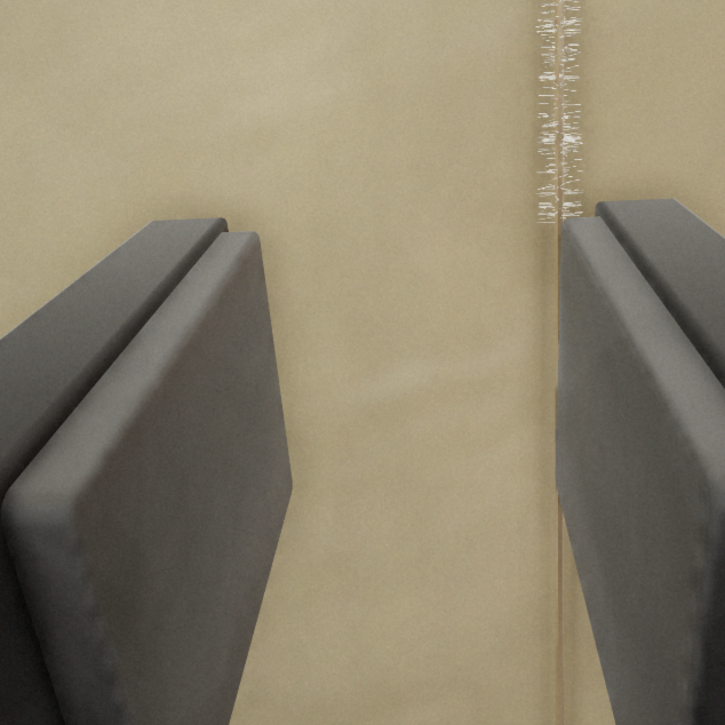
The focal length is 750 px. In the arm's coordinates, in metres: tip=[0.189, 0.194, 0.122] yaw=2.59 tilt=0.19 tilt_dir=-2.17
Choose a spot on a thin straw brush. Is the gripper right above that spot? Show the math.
Thin straw brush: pixel (558, 173)
Spot straight below the gripper: (420, 295)
Offset right in the picture ≈ 0.017 m
Offset up in the picture ≈ 0.014 m
Picture right, in the arm's axes = (cos(yaw), sin(yaw)) = (cos(2.59), sin(2.59)) = (-0.852, 0.524)
Picture up, in the arm's axes = (-sin(yaw), cos(yaw)) = (-0.524, -0.852)
Move = offset right * picture right + offset up * picture up = 0.017 * (-0.852, 0.524) + 0.014 * (-0.524, -0.852) = (-0.022, -0.003) m
Goal = tip + move = (0.189, 0.194) + (-0.022, -0.003) = (0.167, 0.191) m
Distance to move = sqrt((-0.022)^2 + (-0.003)^2) = 0.022 m
Lined up (within 0.02 m)? 0.022 >= 0.02, so no
